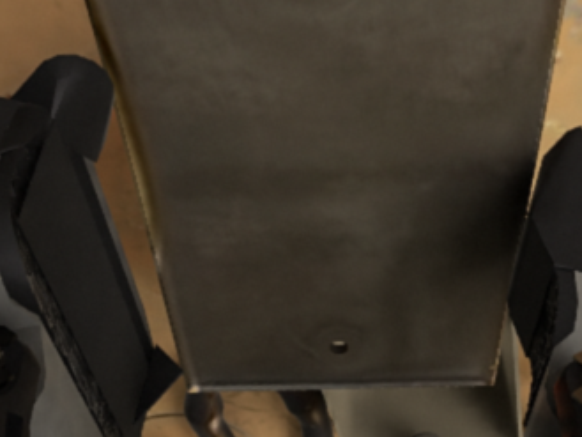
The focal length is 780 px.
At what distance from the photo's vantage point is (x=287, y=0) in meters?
0.11

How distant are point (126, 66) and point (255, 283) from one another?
0.05 metres

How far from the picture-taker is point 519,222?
13.2cm

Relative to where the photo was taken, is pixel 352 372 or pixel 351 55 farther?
pixel 352 372

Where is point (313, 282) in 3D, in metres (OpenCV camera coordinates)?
(0.004, 0.012, 0.145)

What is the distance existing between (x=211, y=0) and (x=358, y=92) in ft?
0.08

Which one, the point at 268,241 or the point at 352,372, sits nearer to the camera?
the point at 268,241

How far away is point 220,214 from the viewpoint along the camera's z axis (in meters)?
0.14

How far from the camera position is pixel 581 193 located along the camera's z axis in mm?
110

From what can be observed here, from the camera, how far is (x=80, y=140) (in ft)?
0.33

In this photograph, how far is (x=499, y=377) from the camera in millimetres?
260

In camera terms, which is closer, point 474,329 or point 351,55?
point 351,55

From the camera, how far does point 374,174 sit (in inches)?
5.03

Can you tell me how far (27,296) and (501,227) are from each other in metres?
0.08

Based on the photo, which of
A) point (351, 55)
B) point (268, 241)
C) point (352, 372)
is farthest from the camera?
point (352, 372)

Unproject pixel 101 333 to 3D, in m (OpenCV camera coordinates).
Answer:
(-0.026, 0.016, 0.112)

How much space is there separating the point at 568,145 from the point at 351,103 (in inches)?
1.34

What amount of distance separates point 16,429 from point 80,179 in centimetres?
3.9

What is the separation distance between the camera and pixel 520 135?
12.1cm

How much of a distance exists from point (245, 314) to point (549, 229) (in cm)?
6.6

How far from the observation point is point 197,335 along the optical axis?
15.6 centimetres

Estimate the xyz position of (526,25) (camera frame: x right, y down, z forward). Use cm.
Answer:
(3.3, -2.7, 11.0)

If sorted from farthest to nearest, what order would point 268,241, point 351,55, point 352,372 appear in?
point 352,372 → point 268,241 → point 351,55
